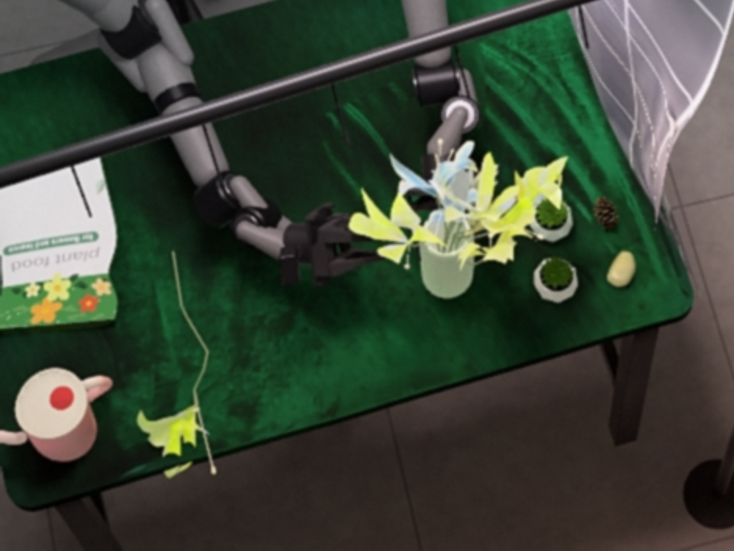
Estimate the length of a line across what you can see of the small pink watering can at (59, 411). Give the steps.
Physical span ≈ 11.6 cm
Edge pixels: (17, 398), (95, 423)
Span in pixels = √((95 - 17)² + (423 - 398)²) = 82 px
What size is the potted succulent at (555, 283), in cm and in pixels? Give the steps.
Physical span ≈ 6.5 cm
Edge pixels: (555, 256), (555, 302)
Span in pixels = 302 - 256 = 46 px
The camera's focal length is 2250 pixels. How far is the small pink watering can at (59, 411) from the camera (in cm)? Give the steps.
Distance from the camera = focal length · physical span / span in pixels = 2250 · 11.6 / 82 = 318.3 cm
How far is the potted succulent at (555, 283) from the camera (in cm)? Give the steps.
Distance from the camera = focal length · physical span / span in pixels = 2250 · 6.5 / 46 = 317.9 cm
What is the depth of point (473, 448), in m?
3.87
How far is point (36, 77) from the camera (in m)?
3.36
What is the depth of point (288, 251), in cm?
300.5
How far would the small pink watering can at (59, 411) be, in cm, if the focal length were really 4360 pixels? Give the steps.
Distance from the camera = focal length · physical span / span in pixels = 4360 · 11.6 / 82 = 616.8 cm
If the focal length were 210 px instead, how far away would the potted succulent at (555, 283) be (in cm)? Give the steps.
Distance from the camera = focal length · physical span / span in pixels = 210 · 6.5 / 46 = 29.7 cm
